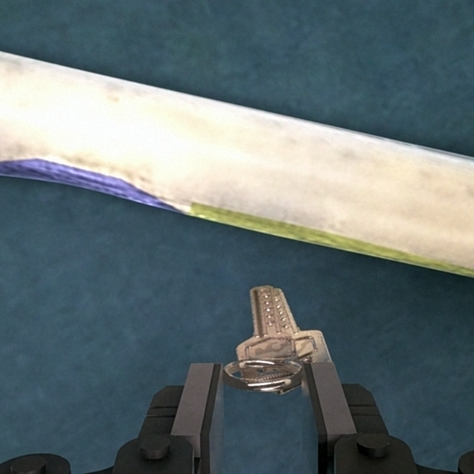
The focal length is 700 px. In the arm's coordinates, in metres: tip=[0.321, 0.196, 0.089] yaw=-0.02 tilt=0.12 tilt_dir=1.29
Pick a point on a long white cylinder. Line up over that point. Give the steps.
Long white cylinder: pixel (259, 159)
Going straight down, the gripper lands at: (253, 325)
Offset right in the picture ≈ 0.002 m
Offset up in the picture ≈ 0.056 m
Picture right, in the arm's axes = (cos(yaw), sin(yaw)) = (cos(-0.02), sin(-0.02)) = (1.000, -0.020)
Picture up, in the arm's axes = (-sin(yaw), cos(yaw)) = (0.020, 1.000)
Move = offset right * picture right + offset up * picture up = 0.002 * (1.000, -0.020) + 0.056 * (0.020, 1.000) = (0.003, 0.056) m
Target = tip + move = (0.321, 0.196) + (0.003, 0.056) = (0.324, 0.252) m
Length of the move = sqrt(0.003^2 + 0.056^2) = 0.056 m
Already lined up (within 0.02 m)? 0.056 >= 0.02, so no
